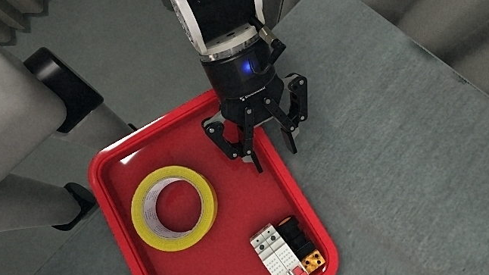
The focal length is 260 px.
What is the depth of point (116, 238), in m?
0.366
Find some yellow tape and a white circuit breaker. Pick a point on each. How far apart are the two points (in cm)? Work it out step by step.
Yellow tape: at (151, 236), depth ≈ 33.9 cm
White circuit breaker: at (291, 269), depth ≈ 32.2 cm
Gap across the image ≈ 18.0 cm
Depth gap = 33.9 - 32.2 = 1.7 cm
Distance = √(gap across the image² + depth gap²) = √(18.0² + 1.7²) = 18.1 cm
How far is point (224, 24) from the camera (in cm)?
24.6
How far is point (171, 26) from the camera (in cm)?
129.5
